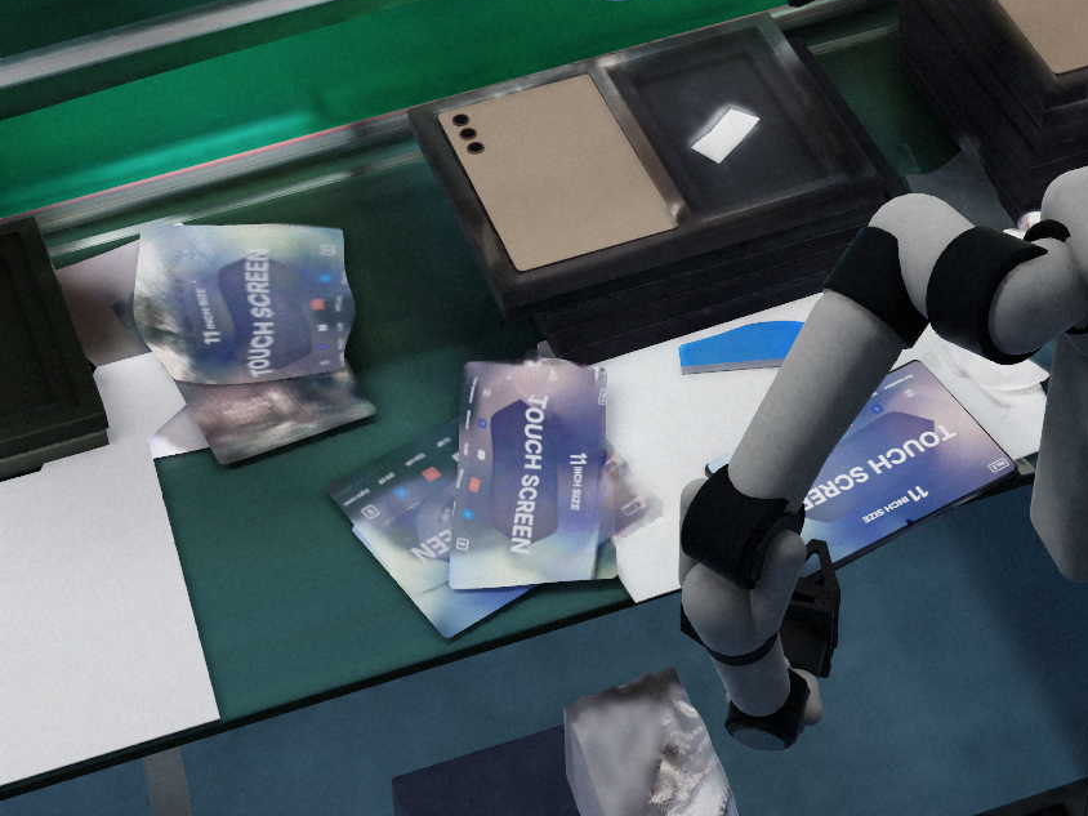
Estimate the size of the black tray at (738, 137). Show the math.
True size ≈ 40.7 cm
Edges: (452, 210), (829, 101)
Size in pixels = √((829 - 452)² + (210 - 101)²) = 392 px
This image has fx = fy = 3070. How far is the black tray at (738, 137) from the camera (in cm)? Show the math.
Depth = focal length · true size / size in pixels = 3070 · 40.7 / 392 = 318.7 cm
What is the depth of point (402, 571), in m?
2.874
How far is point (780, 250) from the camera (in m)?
3.052
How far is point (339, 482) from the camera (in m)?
2.946
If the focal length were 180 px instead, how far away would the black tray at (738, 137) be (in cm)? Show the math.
Depth = focal length · true size / size in pixels = 180 · 40.7 / 392 = 18.7 cm
